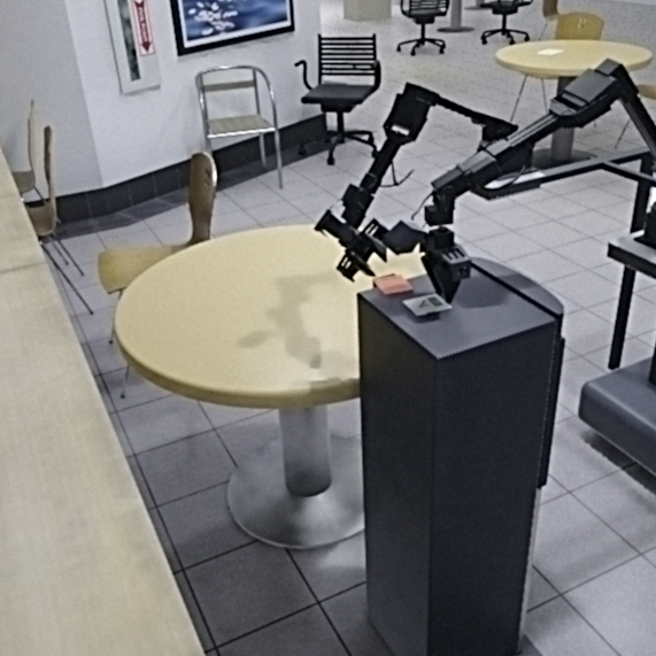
Query: Please verify whether the lens is less than 1.9 metres from the tall dark box at x=454, y=493.
Result: Yep
Query: State how much farther from the camera the surface at x=638, y=431 is than the white sachet at x=422, y=303.
Result: 0.89 metres
Query: What is the true 3D distance from the tall dark box at x=454, y=493 to the white sachet at x=422, y=303?
Result: 0.38 metres
Query: What's the camera's distance to the surface at x=539, y=629?
Result: 1.95 metres
Query: Camera distance of the surface at x=14, y=638?
Result: 1.13 metres
Query: Depth reading at the surface at x=66, y=523?
Result: 1.34 metres
